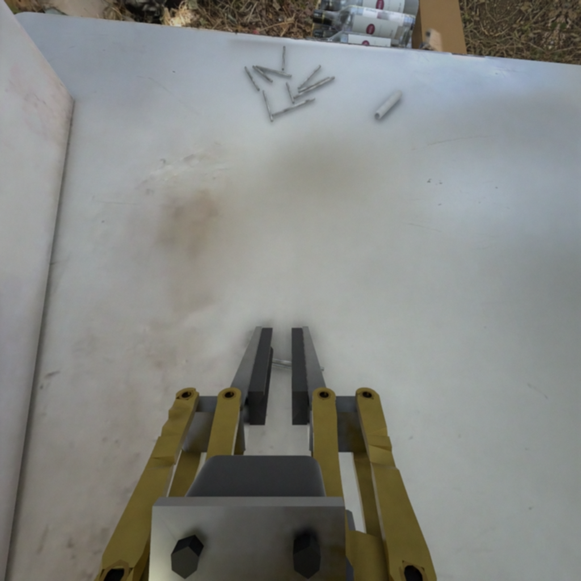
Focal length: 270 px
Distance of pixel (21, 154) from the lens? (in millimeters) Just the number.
213
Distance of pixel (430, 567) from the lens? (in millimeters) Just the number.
61
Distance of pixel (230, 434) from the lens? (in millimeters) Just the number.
96
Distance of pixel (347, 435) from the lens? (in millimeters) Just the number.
116
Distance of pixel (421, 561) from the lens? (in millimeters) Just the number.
62
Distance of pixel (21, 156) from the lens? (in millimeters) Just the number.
213
